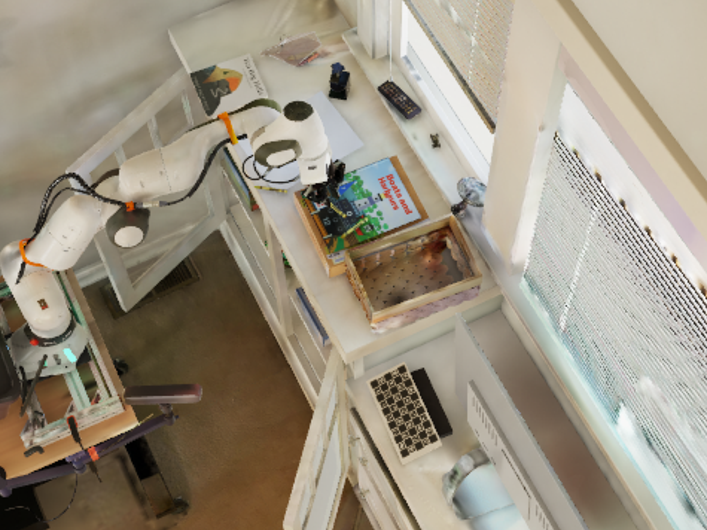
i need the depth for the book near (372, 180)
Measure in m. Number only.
3.37

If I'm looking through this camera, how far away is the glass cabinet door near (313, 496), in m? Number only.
3.39

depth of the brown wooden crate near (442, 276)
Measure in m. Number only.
3.29

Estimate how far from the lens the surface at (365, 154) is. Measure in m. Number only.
3.49

